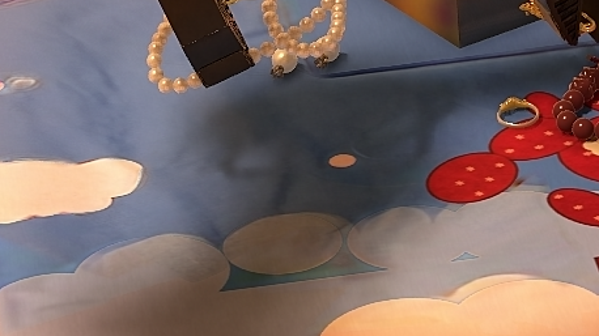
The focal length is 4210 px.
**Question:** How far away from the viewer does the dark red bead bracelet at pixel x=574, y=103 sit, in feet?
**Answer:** 7.0 ft

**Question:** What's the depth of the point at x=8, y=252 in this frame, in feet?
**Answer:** 6.8 ft

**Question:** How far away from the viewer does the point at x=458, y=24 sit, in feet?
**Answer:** 7.3 ft

